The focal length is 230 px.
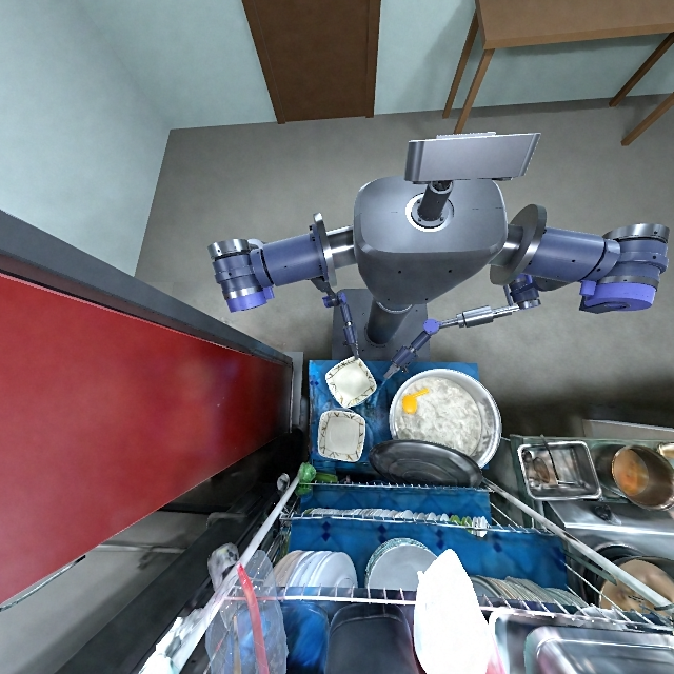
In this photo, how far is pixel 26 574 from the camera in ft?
1.09

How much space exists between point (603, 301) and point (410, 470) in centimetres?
84.0

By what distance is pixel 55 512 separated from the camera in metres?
0.36

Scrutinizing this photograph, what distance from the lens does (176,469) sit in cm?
60.9

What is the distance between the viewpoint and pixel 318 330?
6.062 ft

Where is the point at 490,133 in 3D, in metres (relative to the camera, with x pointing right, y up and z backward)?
(0.200, 0.266, -0.301)

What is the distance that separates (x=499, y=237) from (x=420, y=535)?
0.81 metres

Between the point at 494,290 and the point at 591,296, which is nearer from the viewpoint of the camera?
the point at 591,296

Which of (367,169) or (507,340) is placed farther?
(367,169)

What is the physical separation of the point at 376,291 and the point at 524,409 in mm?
1676

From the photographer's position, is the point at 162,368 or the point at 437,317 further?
the point at 437,317

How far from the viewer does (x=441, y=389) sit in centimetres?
108.2

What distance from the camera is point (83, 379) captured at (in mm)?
400

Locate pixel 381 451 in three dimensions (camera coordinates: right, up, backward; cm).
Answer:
(19.6, -49.9, -100.7)

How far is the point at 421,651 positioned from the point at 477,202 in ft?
2.25

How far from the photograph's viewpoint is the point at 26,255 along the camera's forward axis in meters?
0.33

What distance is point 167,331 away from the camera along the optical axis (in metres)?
0.58
